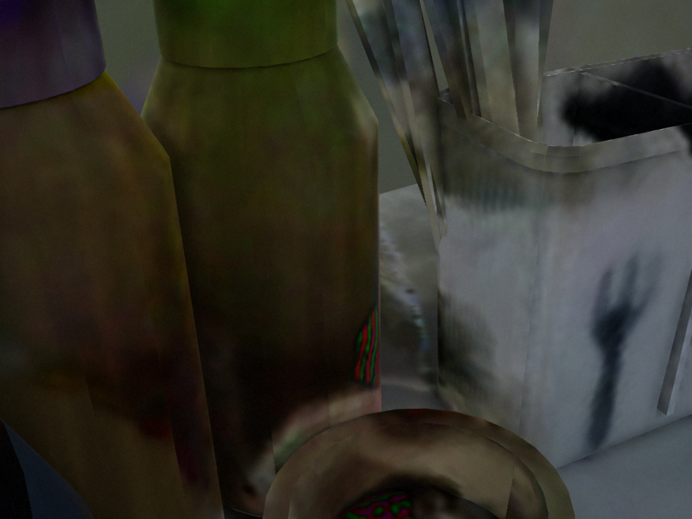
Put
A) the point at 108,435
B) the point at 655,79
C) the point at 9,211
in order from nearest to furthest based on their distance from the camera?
the point at 9,211 < the point at 108,435 < the point at 655,79

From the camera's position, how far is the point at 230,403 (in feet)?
0.711

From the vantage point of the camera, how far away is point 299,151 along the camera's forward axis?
0.183 metres

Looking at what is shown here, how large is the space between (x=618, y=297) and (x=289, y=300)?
0.099m

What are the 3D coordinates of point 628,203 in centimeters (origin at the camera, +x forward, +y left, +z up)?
(20.9, -7.7, 1.5)

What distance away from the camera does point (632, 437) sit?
267 millimetres

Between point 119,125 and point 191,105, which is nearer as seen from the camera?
point 119,125

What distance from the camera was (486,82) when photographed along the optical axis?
8.06 inches

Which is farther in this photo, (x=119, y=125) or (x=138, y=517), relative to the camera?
(x=138, y=517)

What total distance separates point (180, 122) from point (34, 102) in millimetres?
45

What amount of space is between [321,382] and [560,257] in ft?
0.243

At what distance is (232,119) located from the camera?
180mm

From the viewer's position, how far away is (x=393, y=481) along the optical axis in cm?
20.0

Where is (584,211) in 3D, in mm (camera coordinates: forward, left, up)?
(203, -63, 13)

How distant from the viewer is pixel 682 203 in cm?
21.9

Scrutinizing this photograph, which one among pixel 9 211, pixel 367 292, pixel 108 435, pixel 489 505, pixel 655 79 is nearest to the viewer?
pixel 9 211

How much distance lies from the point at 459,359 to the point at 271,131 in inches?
4.70

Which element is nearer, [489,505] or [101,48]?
[101,48]

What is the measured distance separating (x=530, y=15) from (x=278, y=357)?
0.115 meters

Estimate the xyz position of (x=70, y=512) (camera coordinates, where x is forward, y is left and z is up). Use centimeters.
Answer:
(8.6, 3.1, -2.8)

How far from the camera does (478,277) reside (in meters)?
0.238

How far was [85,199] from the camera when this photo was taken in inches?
5.77

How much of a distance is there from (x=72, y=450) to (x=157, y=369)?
0.024 meters
